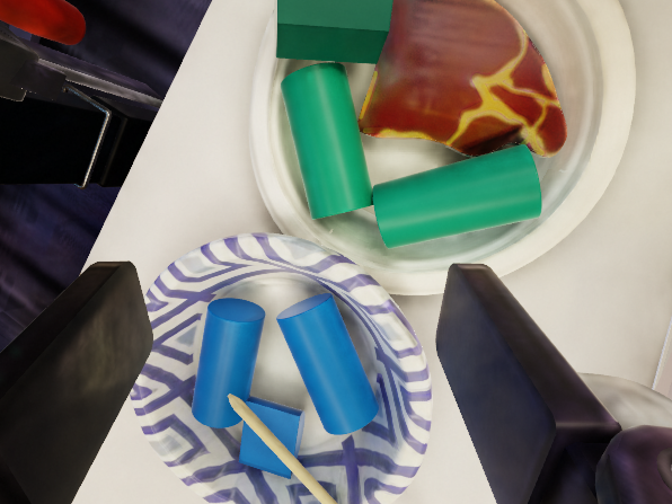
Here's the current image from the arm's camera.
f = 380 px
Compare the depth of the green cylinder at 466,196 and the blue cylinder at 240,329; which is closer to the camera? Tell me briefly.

The green cylinder is closest.

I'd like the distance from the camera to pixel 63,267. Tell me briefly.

I'd say 114.0 centimeters.

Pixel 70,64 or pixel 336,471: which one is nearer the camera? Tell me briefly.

Pixel 70,64 is closest.

